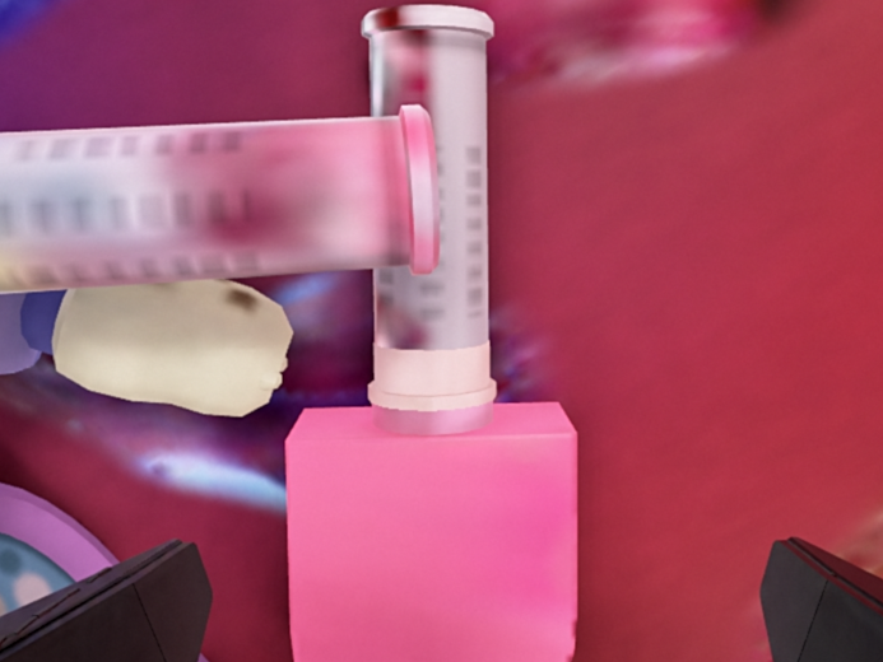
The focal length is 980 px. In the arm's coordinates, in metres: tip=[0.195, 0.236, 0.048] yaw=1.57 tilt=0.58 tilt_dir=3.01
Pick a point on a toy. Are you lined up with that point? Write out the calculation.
Toy: at (14, 220)
Going straight down, the gripper lands at: (465, 419)
Offset right in the image: about -0.056 m
Offset up in the image: about 0.036 m
Image right, in the arm's axes = (cos(yaw), sin(yaw)) = (cos(1.57), sin(1.57)) = (0.001, 1.000)
Image up, in the arm's axes = (-sin(yaw), cos(yaw)) = (-1.000, 0.001)
Move = offset right * image right + offset up * image up = -0.056 * (0.001, 1.000) + 0.036 * (-1.000, 0.001) = (-0.036, -0.056) m
Goal = tip + move = (0.195, 0.236) + (-0.036, -0.056) = (0.159, 0.180) m
Distance to move = sqrt((-0.036)^2 + (-0.056)^2) = 0.067 m
Lined up (within 0.02 m)? 0.067 >= 0.02, so no
